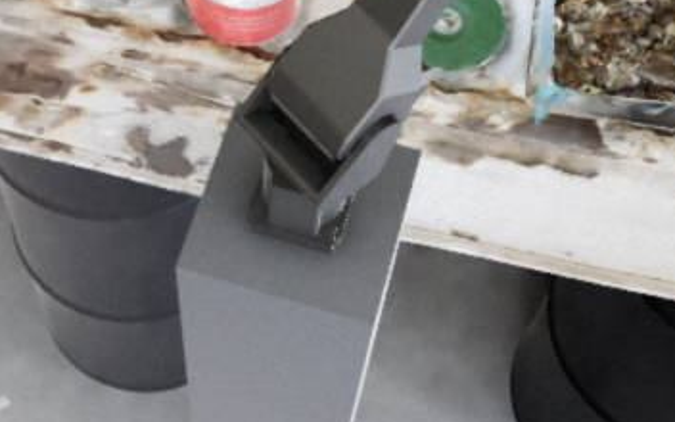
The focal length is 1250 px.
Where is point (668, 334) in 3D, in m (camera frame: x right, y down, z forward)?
(0.365, 0.136, 1.445)

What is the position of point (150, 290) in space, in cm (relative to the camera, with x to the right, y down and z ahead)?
(-24.5, 10.4, 162.9)

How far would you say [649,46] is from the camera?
106.9cm

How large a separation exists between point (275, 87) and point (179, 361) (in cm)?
117.5

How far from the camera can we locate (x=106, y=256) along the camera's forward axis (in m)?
1.525

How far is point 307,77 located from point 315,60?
12 mm

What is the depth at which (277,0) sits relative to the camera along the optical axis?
1.003 metres

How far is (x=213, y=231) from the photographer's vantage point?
2.847ft

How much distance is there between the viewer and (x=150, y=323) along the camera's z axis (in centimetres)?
172.5

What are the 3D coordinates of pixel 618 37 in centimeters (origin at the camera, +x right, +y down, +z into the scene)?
(23.5, -14.7, 107.3)

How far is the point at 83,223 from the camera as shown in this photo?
1450 millimetres

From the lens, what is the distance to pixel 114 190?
4.505 feet

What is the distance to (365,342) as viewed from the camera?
0.876 metres

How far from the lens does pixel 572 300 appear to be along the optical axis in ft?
5.406
